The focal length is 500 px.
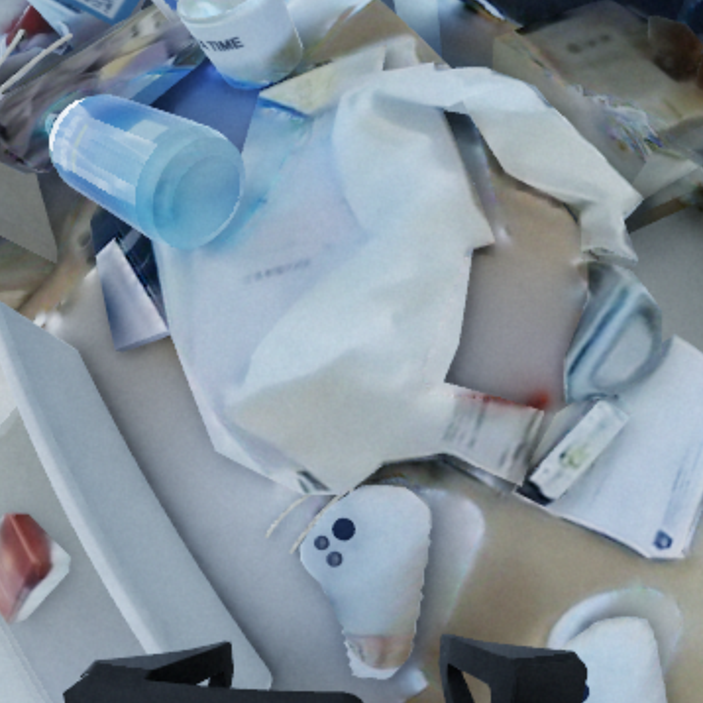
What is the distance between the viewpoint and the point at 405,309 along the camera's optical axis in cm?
29.6

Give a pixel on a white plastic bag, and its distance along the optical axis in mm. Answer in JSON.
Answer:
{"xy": [321, 403], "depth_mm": 297}

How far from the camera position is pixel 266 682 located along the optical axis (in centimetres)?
26.8

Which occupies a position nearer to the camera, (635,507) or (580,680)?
(580,680)

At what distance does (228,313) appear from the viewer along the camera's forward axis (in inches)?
12.85

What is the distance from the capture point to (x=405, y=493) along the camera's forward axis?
283 mm

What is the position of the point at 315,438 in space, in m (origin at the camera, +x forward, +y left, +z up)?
(0.296, 0.022, -0.052)

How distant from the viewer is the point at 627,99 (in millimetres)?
574

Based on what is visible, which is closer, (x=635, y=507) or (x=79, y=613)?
(x=635, y=507)

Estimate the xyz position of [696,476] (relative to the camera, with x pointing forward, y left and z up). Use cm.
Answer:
(26.1, -22.3, -6.8)

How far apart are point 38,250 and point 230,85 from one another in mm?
215

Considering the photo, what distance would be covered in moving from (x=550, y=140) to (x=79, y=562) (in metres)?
0.471

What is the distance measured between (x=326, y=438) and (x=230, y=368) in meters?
0.076

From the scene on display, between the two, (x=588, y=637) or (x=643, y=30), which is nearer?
(x=588, y=637)

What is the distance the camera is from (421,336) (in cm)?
29.3

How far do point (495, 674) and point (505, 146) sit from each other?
317 mm

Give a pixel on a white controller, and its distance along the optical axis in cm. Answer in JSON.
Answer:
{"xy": [372, 529], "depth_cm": 27.0}

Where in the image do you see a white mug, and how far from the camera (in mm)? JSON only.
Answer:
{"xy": [226, 22], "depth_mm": 307}

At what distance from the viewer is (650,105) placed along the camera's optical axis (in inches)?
22.36

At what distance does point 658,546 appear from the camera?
0.850 feet
